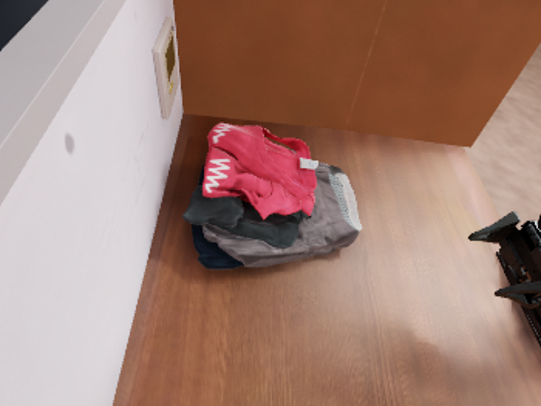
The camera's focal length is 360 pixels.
the spot at pixel (138, 65) → the dark grey garment at (283, 229) length (centimetres) = 33.2
sensor-to-dark grey garment at (283, 229) distance (centimetres) = 64.5
the red shirt at (235, 173) distance from lens (centimetres) = 67.5
viewer distance to the grey folded garment at (334, 207) (centimetres) = 73.9
3D dist the dark navy garment at (210, 253) to the red shirt at (235, 173) (centimetres) = 15.2
the spot at pixel (340, 150) observed depth (centimetres) = 94.8
distant one of the spot at pixel (90, 272), the dark navy garment at (210, 253) = dark navy garment at (210, 253)
